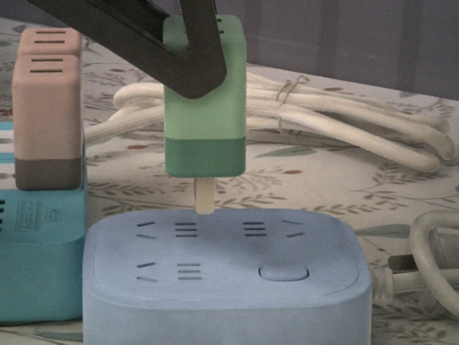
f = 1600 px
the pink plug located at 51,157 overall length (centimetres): 6
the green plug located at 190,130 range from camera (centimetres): 51
